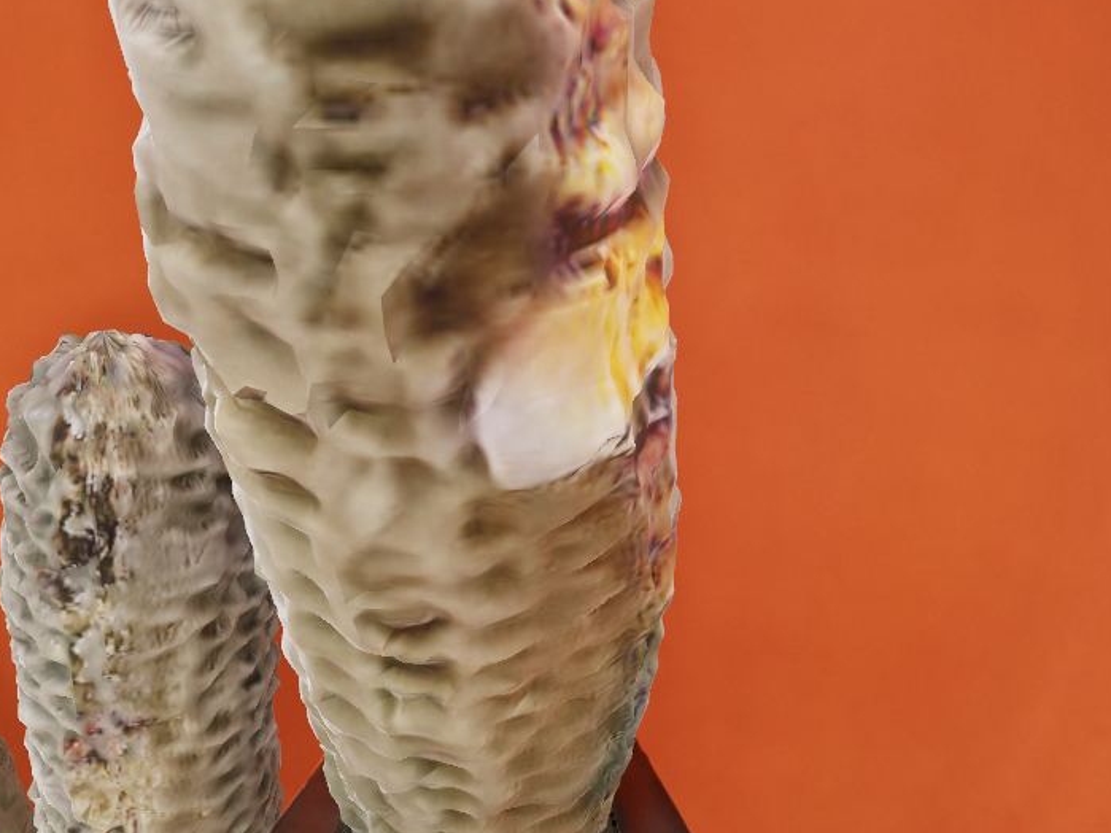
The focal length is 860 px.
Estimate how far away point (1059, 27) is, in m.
0.077
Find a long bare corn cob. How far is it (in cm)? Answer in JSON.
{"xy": [369, 35], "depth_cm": 3.3}
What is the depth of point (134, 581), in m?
0.079
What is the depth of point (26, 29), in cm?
7.7
